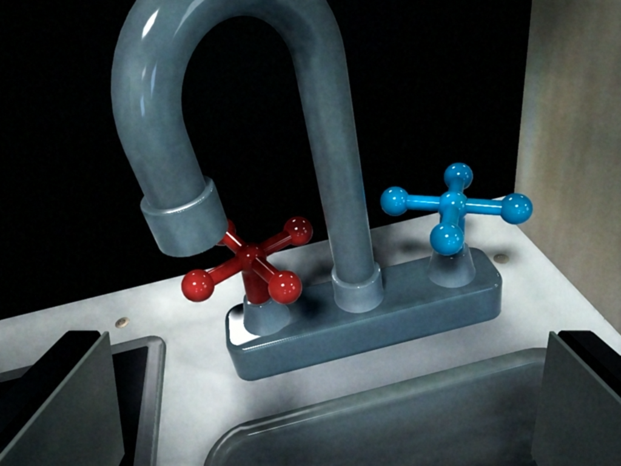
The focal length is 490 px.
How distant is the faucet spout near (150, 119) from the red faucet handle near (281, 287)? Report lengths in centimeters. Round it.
About 8 centimeters, straight-line.
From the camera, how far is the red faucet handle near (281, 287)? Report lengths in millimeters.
It's about 179 millimeters away.
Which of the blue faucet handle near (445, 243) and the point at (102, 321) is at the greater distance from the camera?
Looks like the point at (102, 321).
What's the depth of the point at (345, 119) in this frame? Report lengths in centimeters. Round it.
The depth is 17 centimeters.
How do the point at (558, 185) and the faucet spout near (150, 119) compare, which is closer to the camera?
It's the faucet spout near (150, 119).
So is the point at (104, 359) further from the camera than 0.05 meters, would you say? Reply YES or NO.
YES.
